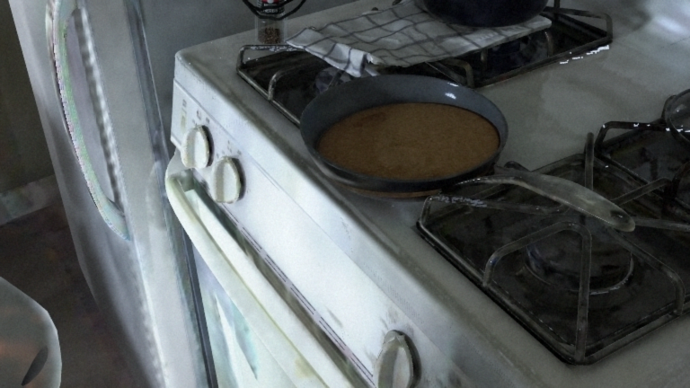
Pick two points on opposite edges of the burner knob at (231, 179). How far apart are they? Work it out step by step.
Actual size ≈ 4.1 cm
Edge pixels: (209, 179), (245, 179)
Apparent size = 245 − 209 = 36 px
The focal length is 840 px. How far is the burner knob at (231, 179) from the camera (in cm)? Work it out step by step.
Depth = focal length × actual size ÷ apparent size = 840 × 4.1 ÷ 36 = 95.7 cm
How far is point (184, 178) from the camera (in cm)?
109.7
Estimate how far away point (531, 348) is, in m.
0.646
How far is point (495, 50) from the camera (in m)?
1.091
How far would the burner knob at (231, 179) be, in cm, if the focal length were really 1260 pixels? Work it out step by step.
Depth = focal length × actual size ÷ apparent size = 1260 × 4.1 ÷ 36 = 143.5 cm
